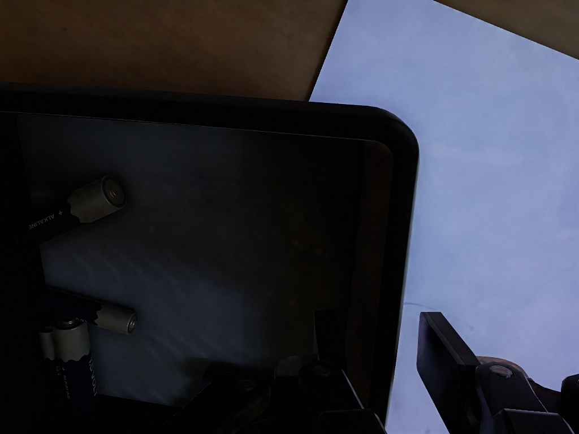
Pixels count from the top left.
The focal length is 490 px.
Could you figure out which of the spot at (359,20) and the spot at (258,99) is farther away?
The spot at (359,20)
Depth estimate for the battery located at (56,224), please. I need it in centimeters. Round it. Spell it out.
Nineteen centimetres
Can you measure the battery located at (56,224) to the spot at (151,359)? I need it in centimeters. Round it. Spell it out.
Eight centimetres
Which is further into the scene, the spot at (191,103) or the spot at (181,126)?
The spot at (181,126)
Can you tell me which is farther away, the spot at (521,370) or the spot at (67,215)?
The spot at (67,215)
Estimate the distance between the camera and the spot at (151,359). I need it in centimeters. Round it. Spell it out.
Twenty-three centimetres
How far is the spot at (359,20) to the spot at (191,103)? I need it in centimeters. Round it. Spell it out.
Seven centimetres
